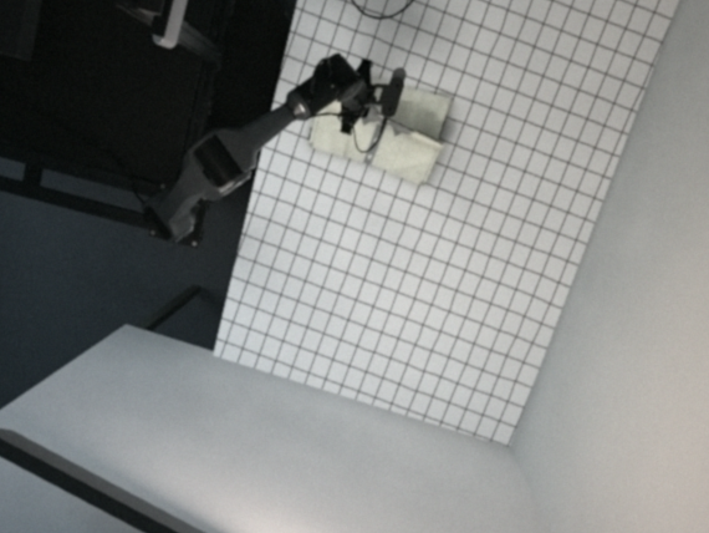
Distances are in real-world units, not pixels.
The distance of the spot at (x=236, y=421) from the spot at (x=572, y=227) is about 2.7 ft.
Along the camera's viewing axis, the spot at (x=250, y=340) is 5.7 ft out.
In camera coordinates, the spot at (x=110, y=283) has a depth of 8.1 ft.
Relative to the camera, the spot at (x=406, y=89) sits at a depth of 5.4 ft.
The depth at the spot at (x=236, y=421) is 4.6 ft.
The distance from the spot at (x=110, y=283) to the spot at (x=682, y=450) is 6.3 ft.
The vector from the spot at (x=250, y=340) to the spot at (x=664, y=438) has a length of 3.1 ft.
